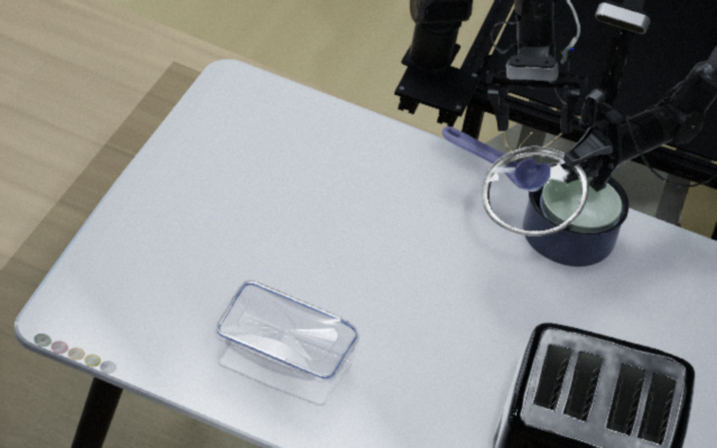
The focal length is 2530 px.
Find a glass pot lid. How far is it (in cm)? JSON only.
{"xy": [545, 187], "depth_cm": 393.2}
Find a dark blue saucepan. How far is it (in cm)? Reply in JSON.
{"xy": [578, 250], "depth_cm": 404.3}
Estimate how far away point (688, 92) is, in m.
4.031
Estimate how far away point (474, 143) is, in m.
4.108
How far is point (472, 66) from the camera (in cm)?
446.4
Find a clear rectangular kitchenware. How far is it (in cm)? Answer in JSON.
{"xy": [329, 345], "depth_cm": 378.1}
